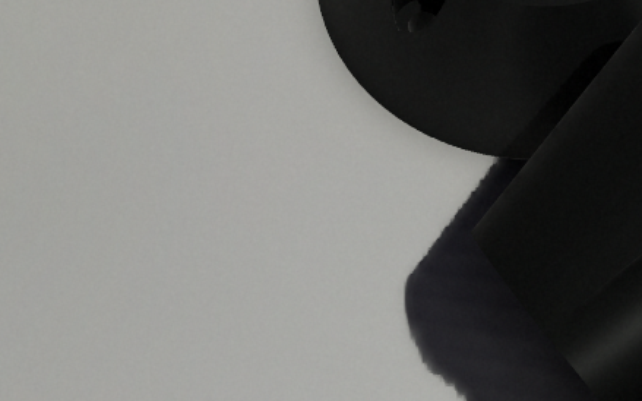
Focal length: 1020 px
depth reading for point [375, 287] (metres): 0.158
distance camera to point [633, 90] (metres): 0.113
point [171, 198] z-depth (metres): 0.167
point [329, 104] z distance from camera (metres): 0.169
